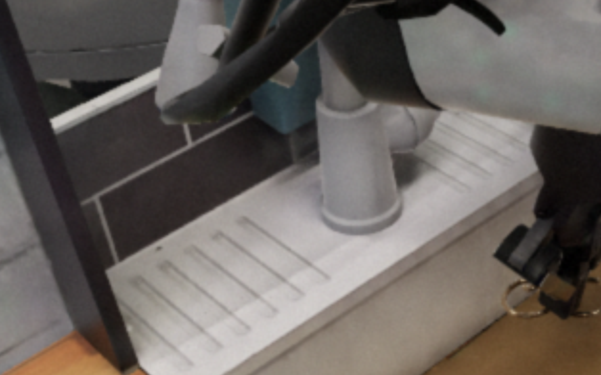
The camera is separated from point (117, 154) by 62.9 centimeters.
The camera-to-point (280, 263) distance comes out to 64.3 centimeters.
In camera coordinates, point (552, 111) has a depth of 39.8 centimeters.
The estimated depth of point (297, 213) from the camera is 67.7 centimeters.
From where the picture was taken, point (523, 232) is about 58.2 centimeters away.
